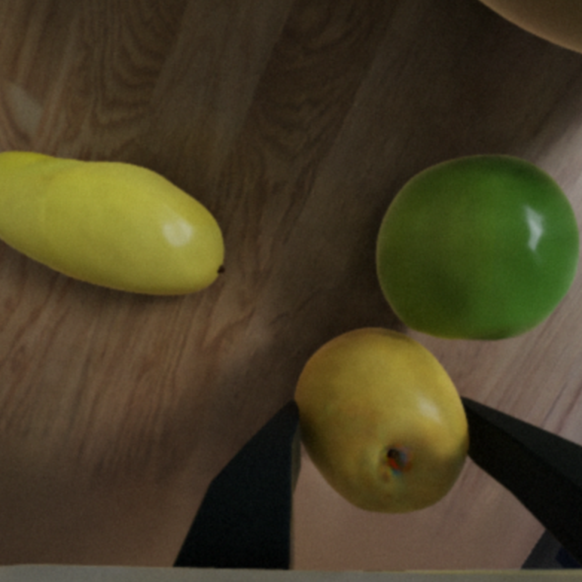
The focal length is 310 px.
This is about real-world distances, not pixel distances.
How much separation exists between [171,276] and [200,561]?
0.106 metres

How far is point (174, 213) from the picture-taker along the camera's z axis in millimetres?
137

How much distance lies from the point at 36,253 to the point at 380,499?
177 mm

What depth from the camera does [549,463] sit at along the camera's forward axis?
0.086m

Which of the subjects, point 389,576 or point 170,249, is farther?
point 170,249

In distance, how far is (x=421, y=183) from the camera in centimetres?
12.6

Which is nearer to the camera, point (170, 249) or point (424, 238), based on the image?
point (424, 238)

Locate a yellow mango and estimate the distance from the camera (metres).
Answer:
[26,201], 0.133 metres

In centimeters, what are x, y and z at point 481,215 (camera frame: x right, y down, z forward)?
(6.7, -2.7, 10.5)

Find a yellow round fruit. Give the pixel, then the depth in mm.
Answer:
(375, 419), 108 mm

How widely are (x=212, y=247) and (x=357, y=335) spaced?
0.266ft

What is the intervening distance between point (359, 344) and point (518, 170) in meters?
0.089

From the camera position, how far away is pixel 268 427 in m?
0.118

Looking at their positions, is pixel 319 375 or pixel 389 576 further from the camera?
pixel 319 375

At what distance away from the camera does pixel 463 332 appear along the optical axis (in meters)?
0.118

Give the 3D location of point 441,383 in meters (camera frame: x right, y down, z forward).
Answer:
(0.059, 0.036, 0.116)

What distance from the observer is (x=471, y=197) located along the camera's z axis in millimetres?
108

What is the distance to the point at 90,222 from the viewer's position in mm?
130

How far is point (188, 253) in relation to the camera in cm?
14.1

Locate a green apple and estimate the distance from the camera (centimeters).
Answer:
(487, 279), 10.6 centimeters
